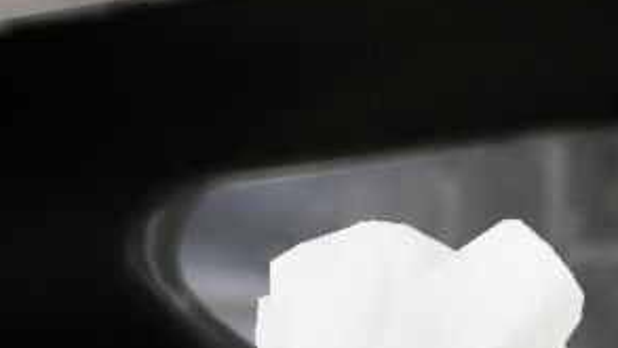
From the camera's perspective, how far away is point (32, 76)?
175 millimetres

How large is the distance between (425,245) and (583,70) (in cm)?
8.8

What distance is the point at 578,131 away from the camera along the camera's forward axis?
23.2cm

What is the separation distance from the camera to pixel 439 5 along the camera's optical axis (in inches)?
6.28

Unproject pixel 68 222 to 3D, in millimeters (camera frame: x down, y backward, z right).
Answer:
(8, -234, -39)

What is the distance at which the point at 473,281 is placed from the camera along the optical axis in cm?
10.4

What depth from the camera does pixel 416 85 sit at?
200mm

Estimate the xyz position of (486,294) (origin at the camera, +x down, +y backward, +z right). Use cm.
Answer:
(0.9, -10.3, 1.3)

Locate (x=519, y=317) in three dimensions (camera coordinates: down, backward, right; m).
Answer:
(0.010, -0.103, 0.015)

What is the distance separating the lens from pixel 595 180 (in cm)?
23.2

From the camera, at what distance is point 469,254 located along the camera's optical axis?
0.10 m

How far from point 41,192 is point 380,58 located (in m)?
0.07

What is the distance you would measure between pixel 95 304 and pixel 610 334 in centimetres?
8.2

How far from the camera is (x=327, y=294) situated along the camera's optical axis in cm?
12.5

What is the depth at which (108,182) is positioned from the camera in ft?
0.78
